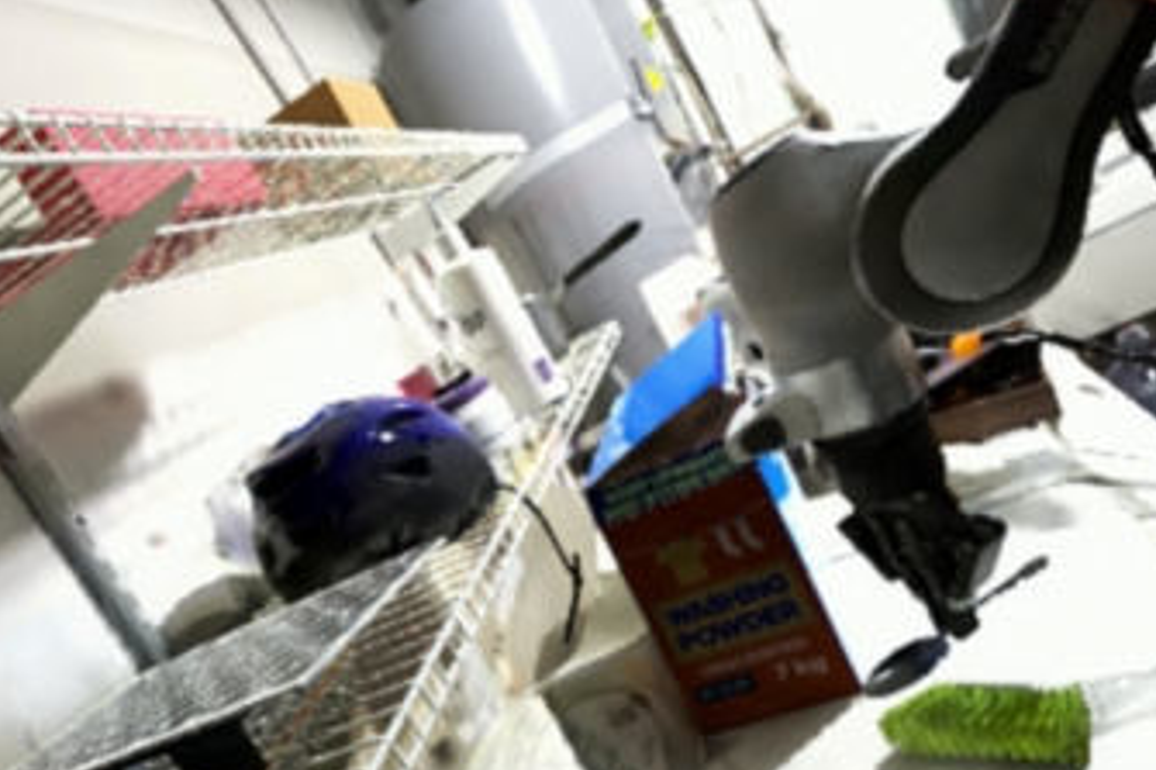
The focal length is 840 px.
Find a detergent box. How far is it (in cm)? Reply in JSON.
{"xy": [750, 543], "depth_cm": 73.2}
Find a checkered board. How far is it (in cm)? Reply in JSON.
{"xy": [194, 751], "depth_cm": 44.2}
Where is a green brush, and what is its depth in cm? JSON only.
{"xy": [1036, 709], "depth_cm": 60.1}
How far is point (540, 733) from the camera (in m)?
0.69
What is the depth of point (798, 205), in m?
0.49
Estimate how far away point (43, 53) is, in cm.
92.0
